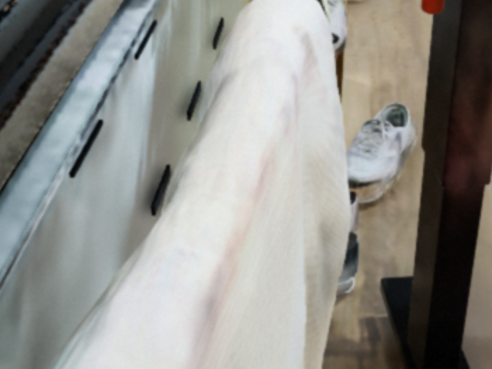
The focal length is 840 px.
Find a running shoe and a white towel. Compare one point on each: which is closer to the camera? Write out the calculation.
Running shoe: at (390, 128), depth ≈ 167.6 cm
White towel: at (198, 276), depth ≈ 27.4 cm
Compare the depths: 27.4 < 167.6
Closer to the camera: white towel
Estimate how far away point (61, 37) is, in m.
0.288
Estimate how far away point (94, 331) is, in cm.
25.7
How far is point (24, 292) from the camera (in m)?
0.256
